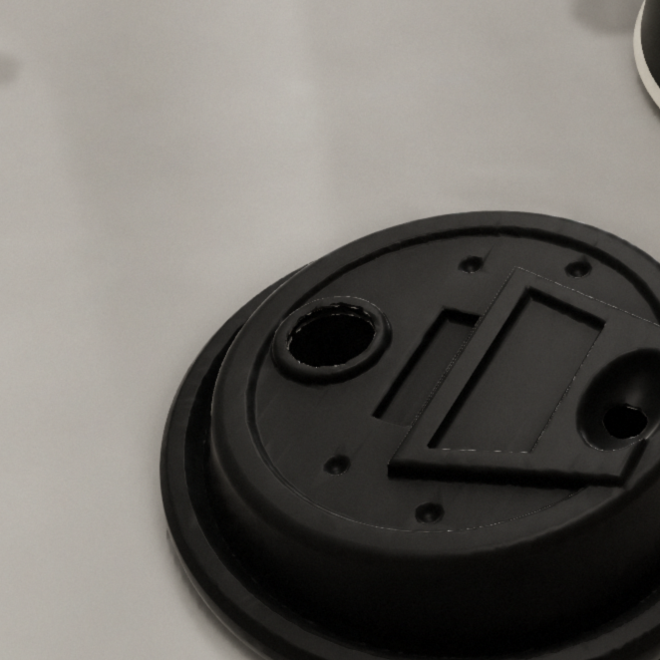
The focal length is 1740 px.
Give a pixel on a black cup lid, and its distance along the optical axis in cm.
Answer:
(355, 577), 22.9 cm

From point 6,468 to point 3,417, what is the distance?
11 millimetres

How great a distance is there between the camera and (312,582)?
0.771 feet

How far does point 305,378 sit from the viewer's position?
0.827 ft

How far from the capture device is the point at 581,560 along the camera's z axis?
0.742ft

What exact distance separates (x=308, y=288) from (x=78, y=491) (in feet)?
0.15

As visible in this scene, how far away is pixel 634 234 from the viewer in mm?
292

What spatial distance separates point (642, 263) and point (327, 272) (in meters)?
0.05

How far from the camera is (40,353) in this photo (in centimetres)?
28.5

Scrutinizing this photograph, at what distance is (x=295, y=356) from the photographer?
279 mm

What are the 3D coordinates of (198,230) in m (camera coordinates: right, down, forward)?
(-0.023, -0.017, 0.302)

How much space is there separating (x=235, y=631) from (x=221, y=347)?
1.99 inches

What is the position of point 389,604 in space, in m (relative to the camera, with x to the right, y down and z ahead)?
(0.008, 0.036, 0.230)

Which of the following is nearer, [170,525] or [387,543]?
[387,543]

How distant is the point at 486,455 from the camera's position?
231 millimetres

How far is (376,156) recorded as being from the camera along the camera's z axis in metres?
0.31

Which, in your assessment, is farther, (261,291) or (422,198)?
(422,198)
